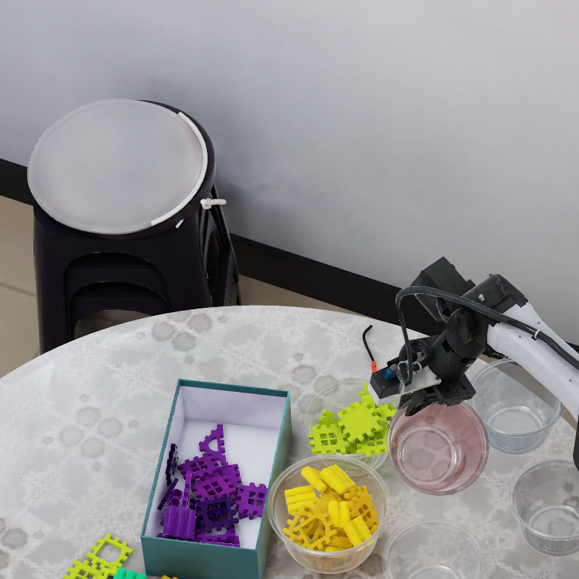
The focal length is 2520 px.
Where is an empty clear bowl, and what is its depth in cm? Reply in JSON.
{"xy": [418, 561], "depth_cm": 355.8}
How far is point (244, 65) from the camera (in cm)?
442.1
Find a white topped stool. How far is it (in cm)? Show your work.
Location: (164, 228)
Edge pixels: (99, 100), (139, 312)
Span in the image = √((139 - 99)² + (312 - 100)²) = 216 px
Physical span ≈ 37.3 cm
Depth = focal length × physical span / span in the image = 2520 × 37.3 / 216 = 435.2 cm
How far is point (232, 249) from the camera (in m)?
4.641
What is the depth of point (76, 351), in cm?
384.3
